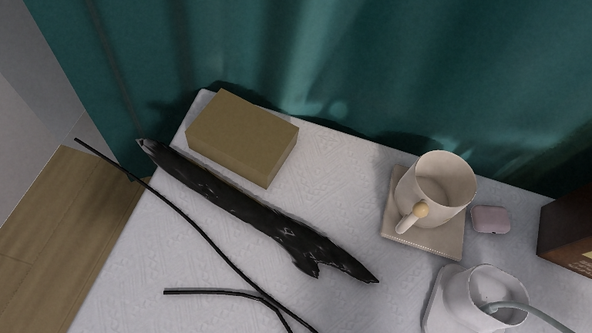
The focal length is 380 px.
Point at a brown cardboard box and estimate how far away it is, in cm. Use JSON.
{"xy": [267, 146], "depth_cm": 64.3}
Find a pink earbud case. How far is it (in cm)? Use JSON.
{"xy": [492, 216], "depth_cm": 65.8}
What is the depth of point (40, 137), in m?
1.357
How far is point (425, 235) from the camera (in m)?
0.645
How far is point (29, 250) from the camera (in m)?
1.284
